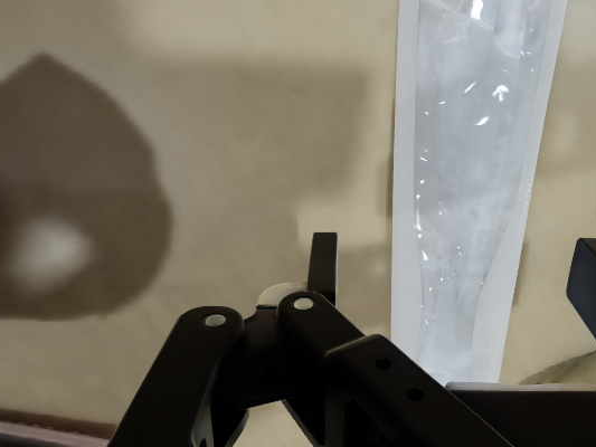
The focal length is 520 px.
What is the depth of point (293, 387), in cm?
11.7
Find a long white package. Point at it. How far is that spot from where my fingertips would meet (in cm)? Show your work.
Where the fingertips would meet: at (449, 251), depth ≈ 17.2 cm
Long white package: at (450, 278), depth ≈ 18.3 cm
Ahead = object depth − fingertip depth = 18.3 − 17.2 = 1.1 cm
Right of the fingertips ≈ 0.2 cm
Down from the fingertips ≈ 1.0 cm
Distance = √(ahead² + right² + down²) = √(1.1² + 0.2² + 1.0²) = 1.5 cm
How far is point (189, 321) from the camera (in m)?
0.108
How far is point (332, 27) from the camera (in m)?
0.166
